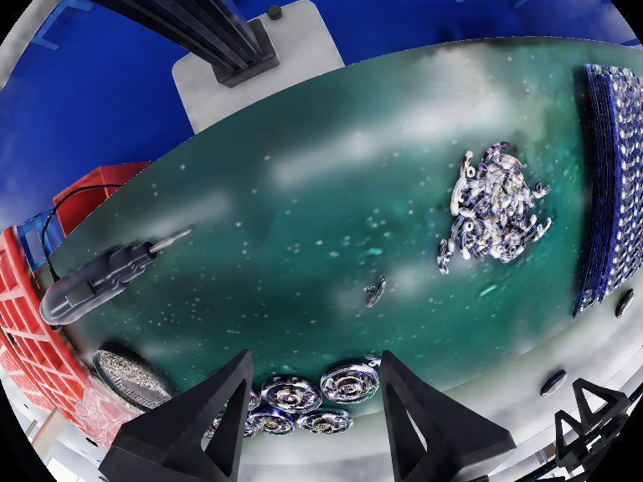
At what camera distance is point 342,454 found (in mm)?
269

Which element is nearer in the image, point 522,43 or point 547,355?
point 522,43

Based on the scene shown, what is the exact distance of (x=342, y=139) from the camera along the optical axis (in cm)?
13.3

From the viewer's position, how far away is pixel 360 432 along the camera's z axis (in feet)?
0.791

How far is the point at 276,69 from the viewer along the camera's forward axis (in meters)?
0.574

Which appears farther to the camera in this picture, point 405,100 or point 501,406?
point 501,406

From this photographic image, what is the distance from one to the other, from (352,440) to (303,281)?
239 mm

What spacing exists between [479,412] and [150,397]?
41.3cm

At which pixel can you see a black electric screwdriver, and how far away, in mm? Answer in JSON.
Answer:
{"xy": [74, 297], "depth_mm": 132}

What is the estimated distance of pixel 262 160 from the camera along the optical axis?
137 mm

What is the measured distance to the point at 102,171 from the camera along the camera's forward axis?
0.567 m

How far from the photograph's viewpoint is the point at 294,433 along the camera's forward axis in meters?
0.244

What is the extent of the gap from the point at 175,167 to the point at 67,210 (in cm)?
104.1

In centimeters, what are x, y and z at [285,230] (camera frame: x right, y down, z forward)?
(-2.2, -0.6, 15.2)

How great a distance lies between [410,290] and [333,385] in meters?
0.103

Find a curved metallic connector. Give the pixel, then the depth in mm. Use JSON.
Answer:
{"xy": [382, 286], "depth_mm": 161}

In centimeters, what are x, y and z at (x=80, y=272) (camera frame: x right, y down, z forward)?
(-18.2, 2.4, 13.5)

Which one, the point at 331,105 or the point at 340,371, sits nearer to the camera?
the point at 331,105

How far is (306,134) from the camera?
13.2cm
